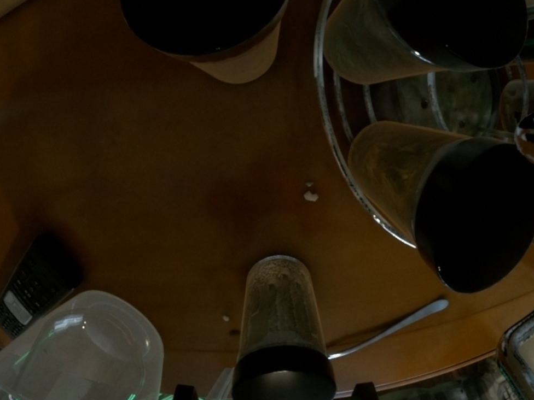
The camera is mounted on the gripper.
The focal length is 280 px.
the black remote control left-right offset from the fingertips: Left by 16.2 centimetres.
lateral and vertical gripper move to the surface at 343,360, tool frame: Right by 6.7 centimetres / down by 9.4 centimetres.
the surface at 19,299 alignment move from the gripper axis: Left by 22.3 centimetres / down by 3.3 centimetres.
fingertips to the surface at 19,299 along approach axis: 6.8 centimetres.
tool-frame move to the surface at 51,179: Left by 16.0 centimetres / up by 6.9 centimetres / forward by 9.3 centimetres.
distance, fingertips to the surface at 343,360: 14.5 centimetres.
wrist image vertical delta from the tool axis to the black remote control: Up by 0.3 centimetres.
